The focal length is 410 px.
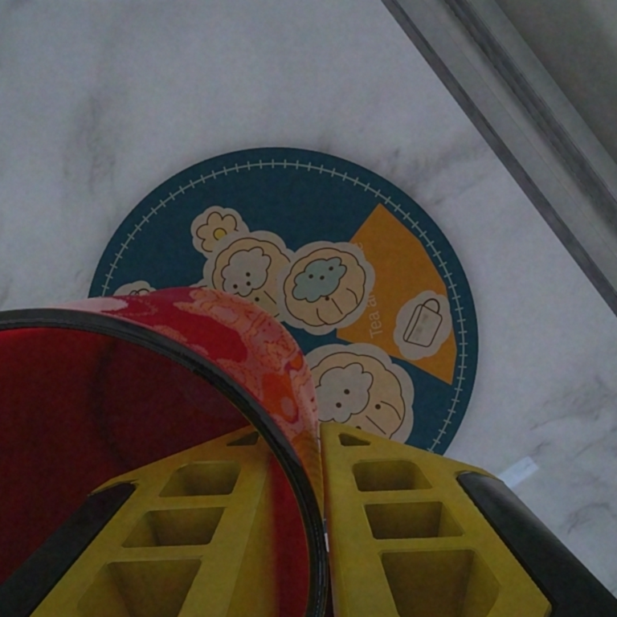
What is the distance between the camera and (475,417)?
0.630 feet

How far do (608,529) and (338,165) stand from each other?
21.1 cm

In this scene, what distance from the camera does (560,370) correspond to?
0.187 metres

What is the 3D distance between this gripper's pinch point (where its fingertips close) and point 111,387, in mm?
85

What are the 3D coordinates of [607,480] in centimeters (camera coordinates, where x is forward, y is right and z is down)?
(19.3, 14.0, 8.0)

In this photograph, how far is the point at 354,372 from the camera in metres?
0.190

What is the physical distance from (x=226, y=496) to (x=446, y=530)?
0.031 m

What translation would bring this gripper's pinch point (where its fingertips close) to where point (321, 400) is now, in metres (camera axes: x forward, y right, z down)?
(0.095, 0.008, 0.015)

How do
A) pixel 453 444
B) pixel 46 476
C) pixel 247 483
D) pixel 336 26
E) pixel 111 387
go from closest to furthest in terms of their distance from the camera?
pixel 247 483 → pixel 46 476 → pixel 111 387 → pixel 336 26 → pixel 453 444

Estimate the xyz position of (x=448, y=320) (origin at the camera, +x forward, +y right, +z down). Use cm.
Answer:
(18.5, 6.3, 0.5)

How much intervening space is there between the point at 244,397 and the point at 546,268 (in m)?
0.167

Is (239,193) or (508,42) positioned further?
(508,42)

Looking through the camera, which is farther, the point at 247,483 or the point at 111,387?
the point at 111,387

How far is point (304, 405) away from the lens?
0.314 ft

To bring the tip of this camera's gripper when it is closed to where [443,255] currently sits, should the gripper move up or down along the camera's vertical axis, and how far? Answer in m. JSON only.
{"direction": "up", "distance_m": 0.051}

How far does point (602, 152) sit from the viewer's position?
0.216 m

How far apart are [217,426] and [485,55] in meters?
0.222

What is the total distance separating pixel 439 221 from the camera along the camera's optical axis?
0.597 feet

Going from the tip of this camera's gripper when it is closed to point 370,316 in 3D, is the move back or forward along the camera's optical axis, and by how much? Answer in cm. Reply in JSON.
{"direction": "forward", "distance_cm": 8.9}

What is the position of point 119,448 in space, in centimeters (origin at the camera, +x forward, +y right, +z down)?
(15.1, -6.9, 5.1)

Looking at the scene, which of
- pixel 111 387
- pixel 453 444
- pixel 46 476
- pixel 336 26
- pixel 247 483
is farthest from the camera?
pixel 453 444

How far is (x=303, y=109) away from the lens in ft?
0.587

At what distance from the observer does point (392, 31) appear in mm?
173

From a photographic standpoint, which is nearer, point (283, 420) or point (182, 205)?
point (283, 420)

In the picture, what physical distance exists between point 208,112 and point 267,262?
2.76 inches

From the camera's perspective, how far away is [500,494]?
58 millimetres

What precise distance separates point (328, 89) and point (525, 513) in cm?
17.4
